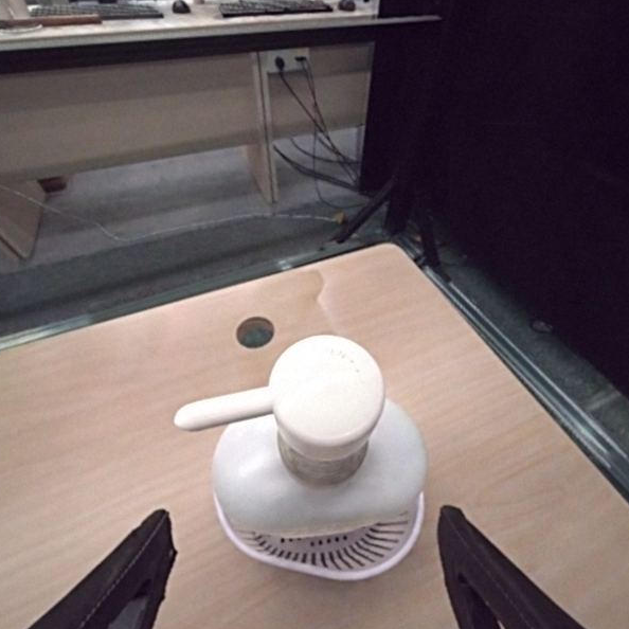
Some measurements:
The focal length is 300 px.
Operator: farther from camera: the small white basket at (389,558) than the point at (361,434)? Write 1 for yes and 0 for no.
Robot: 1
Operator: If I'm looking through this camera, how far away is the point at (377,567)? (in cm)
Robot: 17.6 centimetres
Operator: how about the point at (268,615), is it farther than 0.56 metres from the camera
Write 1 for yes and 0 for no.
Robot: 0
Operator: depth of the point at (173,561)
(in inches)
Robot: 3.3 inches
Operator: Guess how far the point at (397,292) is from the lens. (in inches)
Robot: 16.9 inches
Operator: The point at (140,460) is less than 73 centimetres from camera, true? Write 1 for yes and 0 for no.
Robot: 1
